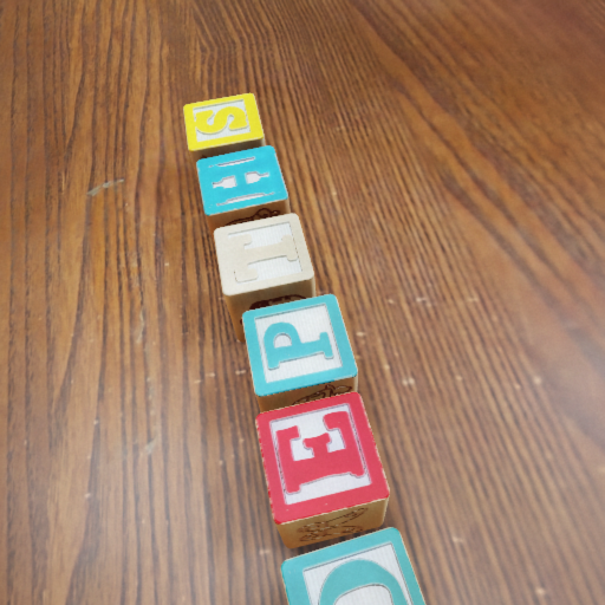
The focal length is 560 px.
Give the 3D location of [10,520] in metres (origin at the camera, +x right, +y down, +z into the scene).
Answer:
(-0.089, 0.067, 0.171)

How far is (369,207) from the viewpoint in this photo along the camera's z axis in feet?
0.77

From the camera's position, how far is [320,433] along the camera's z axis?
14.9 centimetres

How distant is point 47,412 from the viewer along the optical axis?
0.19 meters

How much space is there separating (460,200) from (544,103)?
0.253ft

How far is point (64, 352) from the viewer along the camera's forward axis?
20.4 cm

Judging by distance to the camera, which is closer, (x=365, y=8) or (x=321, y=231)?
(x=321, y=231)

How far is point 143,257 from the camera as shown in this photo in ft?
0.74

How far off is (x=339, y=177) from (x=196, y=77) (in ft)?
0.35

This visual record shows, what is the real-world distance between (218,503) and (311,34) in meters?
0.25

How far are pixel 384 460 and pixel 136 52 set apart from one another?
26.1cm

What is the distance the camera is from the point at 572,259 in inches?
8.35

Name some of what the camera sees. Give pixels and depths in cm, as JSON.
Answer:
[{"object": "cube", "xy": [327, 440], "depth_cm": 14.7}]

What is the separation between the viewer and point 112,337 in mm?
206

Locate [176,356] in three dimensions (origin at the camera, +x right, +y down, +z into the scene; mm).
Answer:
(-45, 19, 200)

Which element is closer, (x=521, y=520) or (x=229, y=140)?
(x=521, y=520)

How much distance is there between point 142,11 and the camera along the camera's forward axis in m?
0.34

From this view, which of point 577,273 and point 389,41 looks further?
point 389,41
